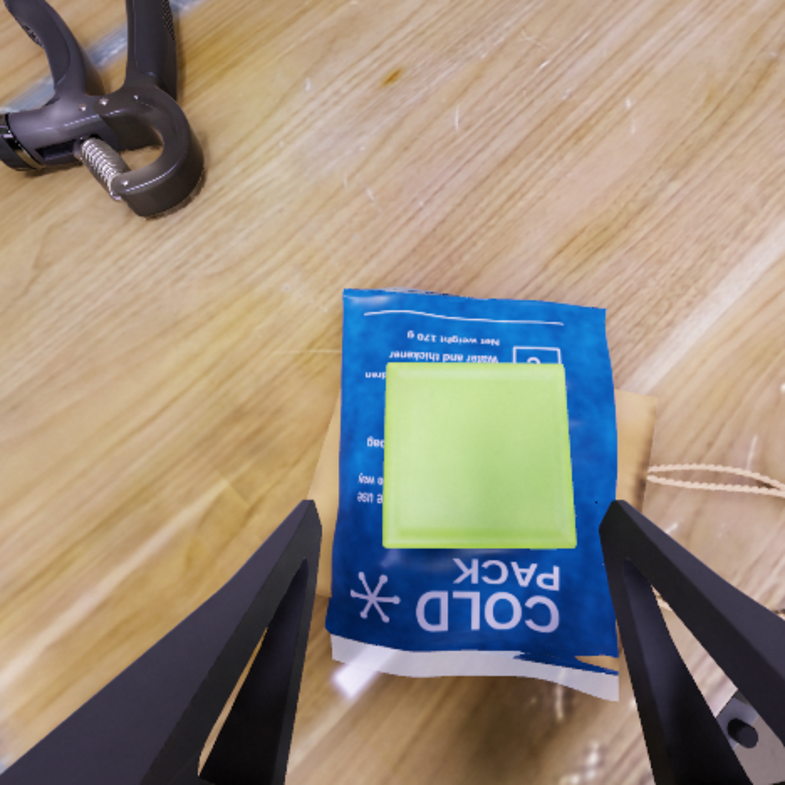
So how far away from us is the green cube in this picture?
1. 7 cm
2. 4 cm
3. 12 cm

3

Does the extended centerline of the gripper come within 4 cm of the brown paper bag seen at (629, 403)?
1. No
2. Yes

1

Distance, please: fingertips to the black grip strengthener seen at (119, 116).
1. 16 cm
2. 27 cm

2

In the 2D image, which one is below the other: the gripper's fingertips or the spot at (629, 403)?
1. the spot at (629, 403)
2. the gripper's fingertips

2

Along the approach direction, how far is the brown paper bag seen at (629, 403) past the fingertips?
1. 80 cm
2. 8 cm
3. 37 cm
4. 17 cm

2

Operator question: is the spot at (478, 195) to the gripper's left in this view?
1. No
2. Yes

1

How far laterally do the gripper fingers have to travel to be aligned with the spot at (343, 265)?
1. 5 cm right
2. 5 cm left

2

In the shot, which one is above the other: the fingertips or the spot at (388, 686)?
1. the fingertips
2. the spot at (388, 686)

1

